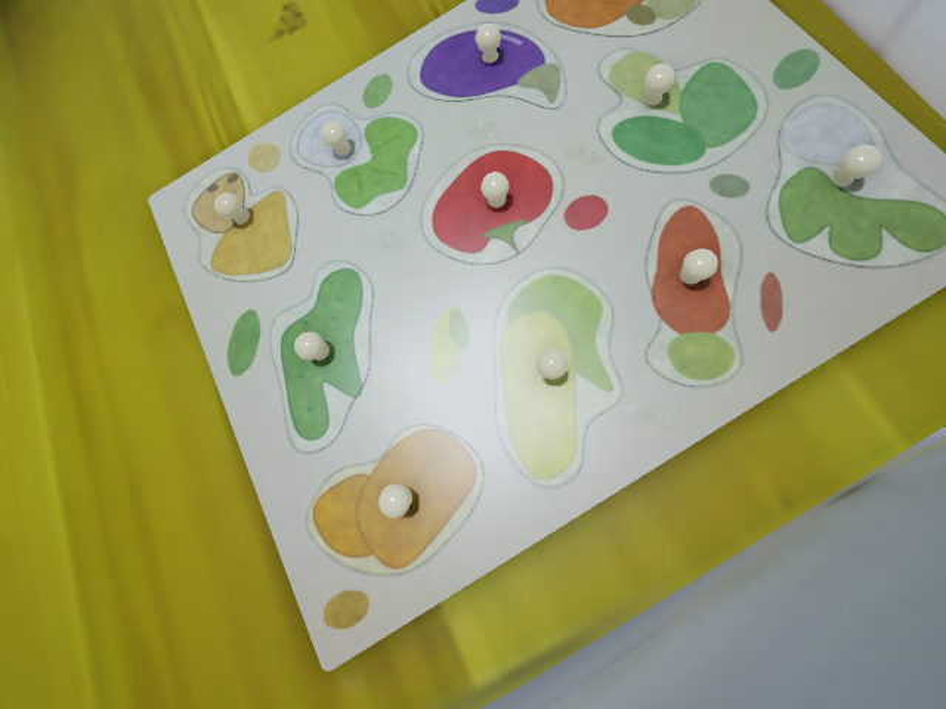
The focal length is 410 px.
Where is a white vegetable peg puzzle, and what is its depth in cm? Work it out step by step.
Position in the image: (408, 370)
Edges: (235, 436), (837, 60)
Size in the image = √((837 - 235)² + (436 - 60)²) = 710 px
True size ≈ 29.4 cm
Distance = focal length · true size / size in the image = 410 · 29.4 / 710 = 17.0 cm
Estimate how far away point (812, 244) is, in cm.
15.4
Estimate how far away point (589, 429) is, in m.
0.15
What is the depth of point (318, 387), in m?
0.17
